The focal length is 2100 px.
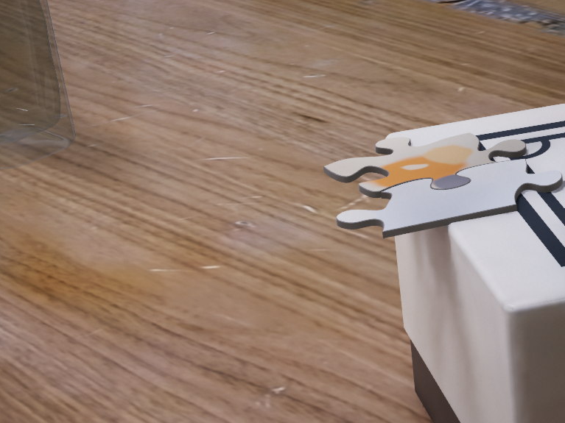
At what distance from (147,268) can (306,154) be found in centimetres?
10.5

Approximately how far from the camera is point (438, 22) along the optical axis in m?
0.917

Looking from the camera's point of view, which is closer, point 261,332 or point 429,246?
point 429,246

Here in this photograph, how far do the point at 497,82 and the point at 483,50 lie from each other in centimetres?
3.9

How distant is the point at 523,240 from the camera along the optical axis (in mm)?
507

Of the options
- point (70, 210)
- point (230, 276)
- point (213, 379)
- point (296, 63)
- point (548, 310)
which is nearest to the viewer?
point (548, 310)

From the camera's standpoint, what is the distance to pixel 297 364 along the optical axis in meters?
0.637

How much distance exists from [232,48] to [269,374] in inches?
12.05

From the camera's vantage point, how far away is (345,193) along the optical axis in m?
0.754

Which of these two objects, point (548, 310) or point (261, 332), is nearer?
point (548, 310)

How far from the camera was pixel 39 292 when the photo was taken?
27.74 inches

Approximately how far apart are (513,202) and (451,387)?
5.7cm

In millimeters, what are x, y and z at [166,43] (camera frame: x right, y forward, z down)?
(-51, 930, -74)

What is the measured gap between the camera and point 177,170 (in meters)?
0.792

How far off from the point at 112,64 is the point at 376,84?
0.127m

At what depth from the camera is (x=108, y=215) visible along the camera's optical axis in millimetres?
758

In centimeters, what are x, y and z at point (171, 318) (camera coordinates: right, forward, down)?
(-3.6, 67.5, 3.5)

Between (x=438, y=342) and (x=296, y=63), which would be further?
(x=296, y=63)

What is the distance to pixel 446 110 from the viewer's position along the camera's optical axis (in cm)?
81.8

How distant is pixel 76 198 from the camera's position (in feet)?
2.547

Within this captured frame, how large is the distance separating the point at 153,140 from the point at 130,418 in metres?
0.224

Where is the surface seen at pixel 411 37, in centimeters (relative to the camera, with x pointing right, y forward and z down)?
(5.5, 90.3, -7.5)

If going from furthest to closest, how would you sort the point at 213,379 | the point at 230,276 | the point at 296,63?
the point at 296,63, the point at 230,276, the point at 213,379
